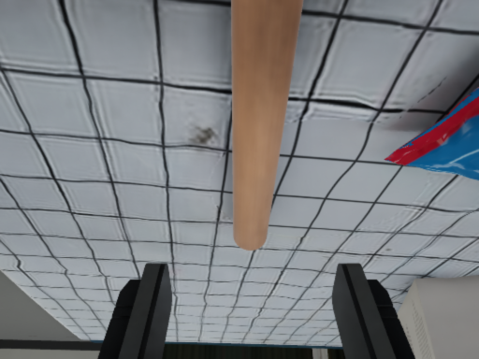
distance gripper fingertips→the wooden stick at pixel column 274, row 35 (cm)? 8.9 cm
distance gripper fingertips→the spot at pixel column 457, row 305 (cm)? 35.1 cm
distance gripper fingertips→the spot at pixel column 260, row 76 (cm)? 8.1 cm
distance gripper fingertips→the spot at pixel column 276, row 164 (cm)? 9.3 cm
